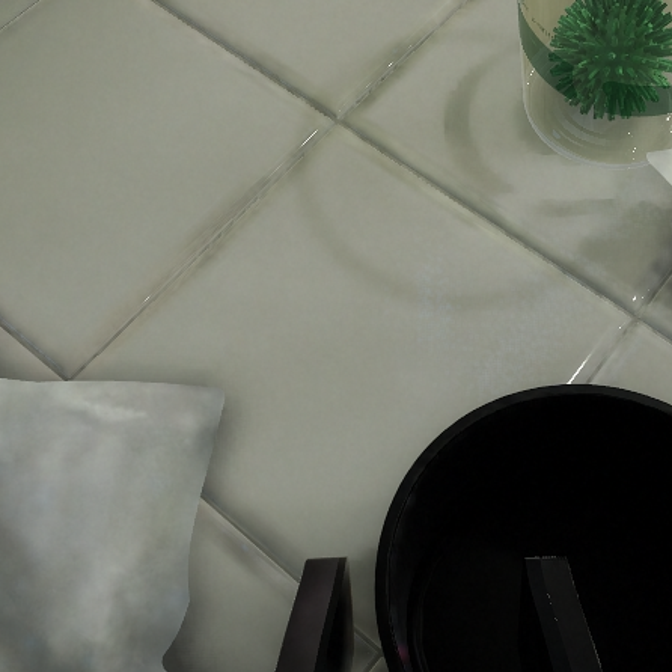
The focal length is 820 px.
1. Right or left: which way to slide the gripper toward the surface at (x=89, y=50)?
left
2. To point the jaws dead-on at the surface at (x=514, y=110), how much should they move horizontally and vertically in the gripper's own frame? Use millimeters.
23 millimetres to the right and 57 millimetres up
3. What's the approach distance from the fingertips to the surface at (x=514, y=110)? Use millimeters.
160 millimetres
